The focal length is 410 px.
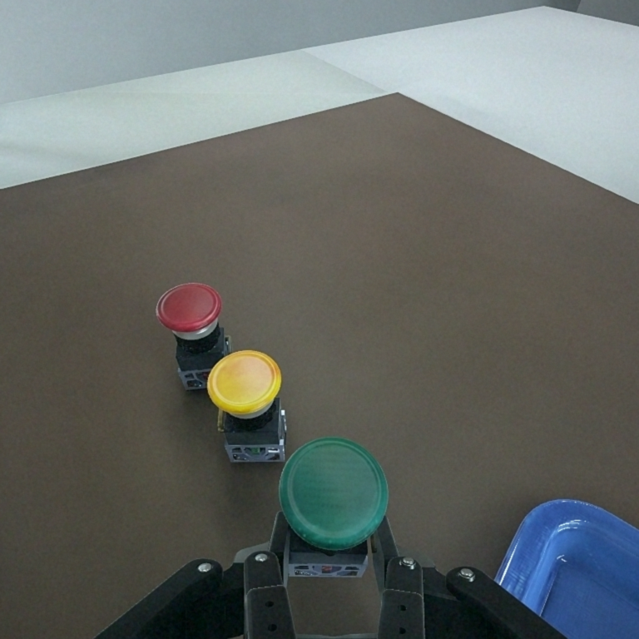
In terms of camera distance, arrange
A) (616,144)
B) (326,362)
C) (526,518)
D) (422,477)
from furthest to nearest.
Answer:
1. (616,144)
2. (326,362)
3. (422,477)
4. (526,518)

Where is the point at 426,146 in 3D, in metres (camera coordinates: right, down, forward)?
(0.149, -0.242, 0.571)

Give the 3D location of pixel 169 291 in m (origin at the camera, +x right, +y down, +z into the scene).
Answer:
(-0.095, -0.018, 0.258)

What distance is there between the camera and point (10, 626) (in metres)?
0.206

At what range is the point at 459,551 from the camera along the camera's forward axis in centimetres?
22.9

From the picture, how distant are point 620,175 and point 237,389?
0.566 metres

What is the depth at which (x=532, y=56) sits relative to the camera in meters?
0.853

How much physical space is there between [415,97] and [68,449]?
27.99 inches

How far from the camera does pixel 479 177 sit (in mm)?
511

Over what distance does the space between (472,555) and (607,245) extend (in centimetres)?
34.9

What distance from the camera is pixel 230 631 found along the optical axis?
134 millimetres

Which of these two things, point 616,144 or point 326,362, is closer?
point 326,362

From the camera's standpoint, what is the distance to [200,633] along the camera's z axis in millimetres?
131

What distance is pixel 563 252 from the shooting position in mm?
410

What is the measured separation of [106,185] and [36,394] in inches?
11.81

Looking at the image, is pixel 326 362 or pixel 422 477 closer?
pixel 422 477

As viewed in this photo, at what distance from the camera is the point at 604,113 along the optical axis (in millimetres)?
651
